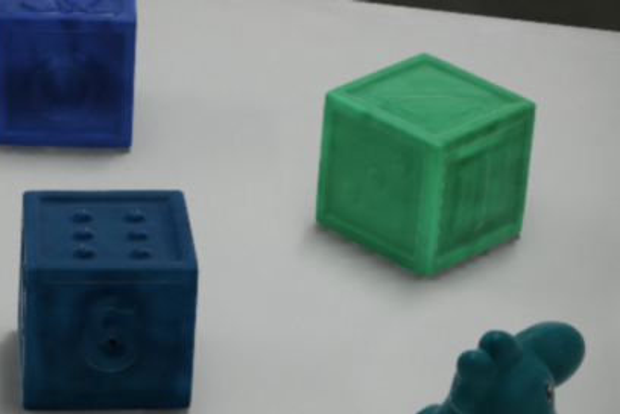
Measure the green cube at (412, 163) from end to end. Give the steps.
Real span: about 7.6 cm
Endpoints: (320, 152), (528, 177)
Span in pixels = sqrt((528 - 320)^2 + (177 - 152)^2) = 209 px
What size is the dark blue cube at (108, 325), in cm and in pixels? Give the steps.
Real span: about 7.4 cm
Endpoints: (108, 190), (108, 410)
Span in pixels = 410 - 190 = 220 px
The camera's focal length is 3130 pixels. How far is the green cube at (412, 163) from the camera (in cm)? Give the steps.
Depth = focal length * real span / span in pixels = 3130 * 7.6 / 209 = 113.8 cm
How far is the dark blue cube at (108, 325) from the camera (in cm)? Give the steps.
Depth = focal length * real span / span in pixels = 3130 * 7.4 / 220 = 105.3 cm
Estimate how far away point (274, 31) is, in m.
1.28
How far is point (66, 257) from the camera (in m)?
1.00
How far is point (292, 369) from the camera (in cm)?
105.1
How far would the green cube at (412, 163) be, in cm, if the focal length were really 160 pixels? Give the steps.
Depth = focal length * real span / span in pixels = 160 * 7.6 / 209 = 5.8 cm
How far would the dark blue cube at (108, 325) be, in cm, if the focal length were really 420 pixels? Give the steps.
Depth = focal length * real span / span in pixels = 420 * 7.4 / 220 = 14.1 cm
